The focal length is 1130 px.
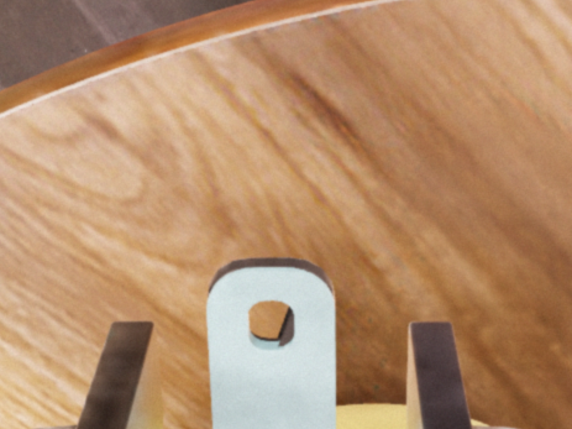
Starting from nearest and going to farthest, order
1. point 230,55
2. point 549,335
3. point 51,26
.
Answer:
point 230,55, point 549,335, point 51,26

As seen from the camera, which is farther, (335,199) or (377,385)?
(377,385)

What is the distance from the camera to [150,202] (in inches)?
10.24

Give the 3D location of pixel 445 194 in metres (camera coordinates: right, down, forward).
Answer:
(0.036, -0.004, 0.256)

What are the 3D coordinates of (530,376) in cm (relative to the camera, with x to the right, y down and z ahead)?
(6.0, 4.0, 27.6)

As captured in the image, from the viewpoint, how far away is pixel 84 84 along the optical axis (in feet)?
0.816

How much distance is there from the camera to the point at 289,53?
9.59 inches

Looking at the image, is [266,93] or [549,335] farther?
[549,335]

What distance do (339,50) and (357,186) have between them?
32mm

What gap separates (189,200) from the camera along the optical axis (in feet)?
0.852

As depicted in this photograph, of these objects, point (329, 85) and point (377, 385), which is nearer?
point (329, 85)

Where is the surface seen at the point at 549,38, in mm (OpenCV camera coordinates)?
(56, -37, 240)

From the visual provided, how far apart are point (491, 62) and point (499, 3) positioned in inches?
0.51

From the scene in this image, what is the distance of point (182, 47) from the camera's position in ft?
0.801

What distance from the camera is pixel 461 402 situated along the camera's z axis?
6.52 inches

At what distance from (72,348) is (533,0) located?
136 millimetres

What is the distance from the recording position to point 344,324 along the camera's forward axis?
0.892 feet

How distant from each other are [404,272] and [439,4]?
0.211ft

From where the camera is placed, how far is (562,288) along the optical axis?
0.870 ft

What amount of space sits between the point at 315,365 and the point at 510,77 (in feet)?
0.292

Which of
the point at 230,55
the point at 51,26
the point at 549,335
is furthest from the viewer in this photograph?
the point at 51,26

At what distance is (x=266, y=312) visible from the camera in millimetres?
271

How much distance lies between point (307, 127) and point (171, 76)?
32 millimetres
